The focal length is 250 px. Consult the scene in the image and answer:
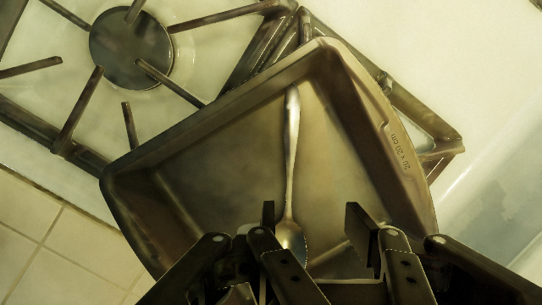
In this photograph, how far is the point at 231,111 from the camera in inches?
8.27

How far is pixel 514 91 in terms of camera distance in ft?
0.896

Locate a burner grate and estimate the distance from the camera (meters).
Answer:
(86, 158), 0.266 meters

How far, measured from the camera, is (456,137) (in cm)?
27.1

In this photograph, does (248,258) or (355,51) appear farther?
(355,51)

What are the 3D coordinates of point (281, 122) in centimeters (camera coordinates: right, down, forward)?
(1.0, -2.8, 24.0)

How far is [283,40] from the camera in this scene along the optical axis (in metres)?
0.246

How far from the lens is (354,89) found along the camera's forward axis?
0.625ft

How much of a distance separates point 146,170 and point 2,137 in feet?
0.553

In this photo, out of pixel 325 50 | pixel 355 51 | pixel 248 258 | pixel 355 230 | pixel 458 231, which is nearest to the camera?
pixel 248 258

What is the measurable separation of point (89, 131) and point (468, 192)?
42.7cm

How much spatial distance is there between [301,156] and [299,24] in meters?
0.125

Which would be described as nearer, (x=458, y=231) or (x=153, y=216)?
(x=153, y=216)

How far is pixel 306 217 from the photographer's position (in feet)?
0.857

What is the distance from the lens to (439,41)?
260 millimetres

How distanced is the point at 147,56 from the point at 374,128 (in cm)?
22.7

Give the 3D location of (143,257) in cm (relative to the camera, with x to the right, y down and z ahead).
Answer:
(-10.7, 8.8, 21.3)

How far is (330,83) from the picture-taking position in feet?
0.696

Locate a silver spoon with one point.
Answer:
[290,235]
